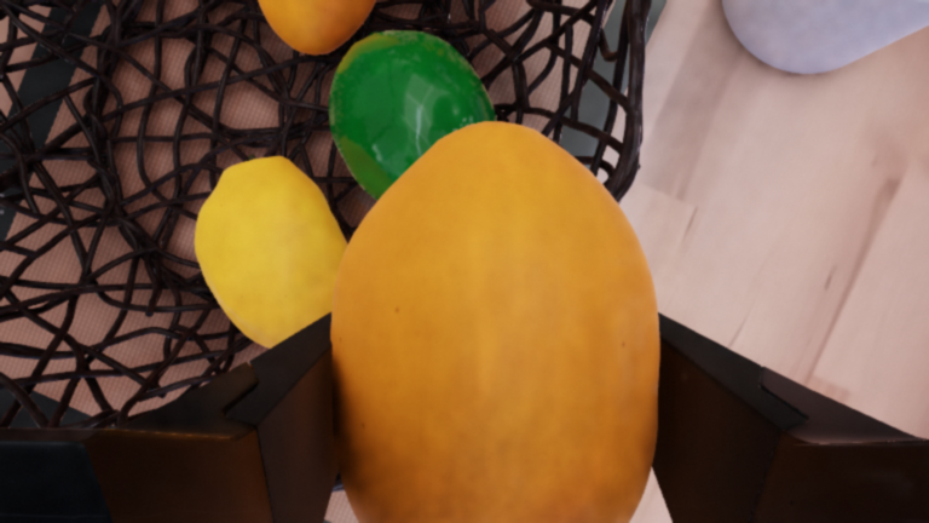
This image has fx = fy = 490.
**Question:** how far r the fingers from the dark brown wire basket at (126, 26)
In cm, please. Reply in plain English.
**Answer:** About 27.7 centimeters from the dark brown wire basket at (126, 26).

